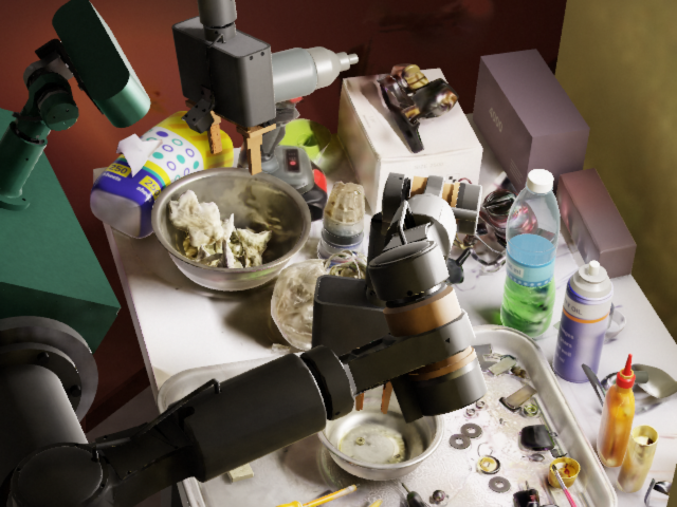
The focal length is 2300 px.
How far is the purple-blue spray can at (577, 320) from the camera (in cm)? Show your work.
Real span ≈ 5.3 cm
Edge pixels: (560, 317), (607, 326)
Span in pixels = √((607 - 560)² + (326 - 317)²) = 48 px
Depth = focal length · real span / span in pixels = 2300 · 5.3 / 48 = 254.0 cm
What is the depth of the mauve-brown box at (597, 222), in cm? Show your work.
Real span ≈ 6.9 cm
Edge pixels: (571, 237), (618, 212)
Span in pixels = √((618 - 571)² + (237 - 212)²) = 53 px
Depth = focal length · real span / span in pixels = 2300 · 6.9 / 53 = 299.4 cm
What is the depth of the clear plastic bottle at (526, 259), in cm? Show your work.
Real span ≈ 5.6 cm
Edge pixels: (505, 258), (555, 261)
Span in pixels = √((555 - 505)² + (261 - 258)²) = 50 px
Depth = focal length · real span / span in pixels = 2300 · 5.6 / 50 = 257.6 cm
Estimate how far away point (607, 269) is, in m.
2.77
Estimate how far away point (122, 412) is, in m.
3.67
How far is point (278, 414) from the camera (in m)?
1.94
